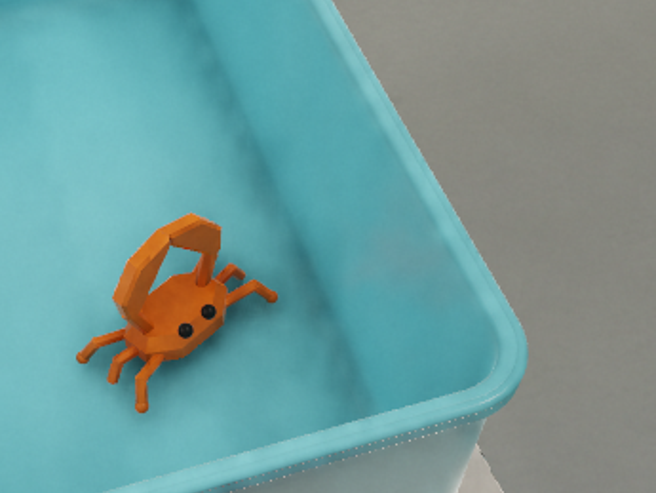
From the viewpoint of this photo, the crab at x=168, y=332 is 35cm away.
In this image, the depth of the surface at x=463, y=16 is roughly 167cm.
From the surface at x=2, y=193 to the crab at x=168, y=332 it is 10cm.
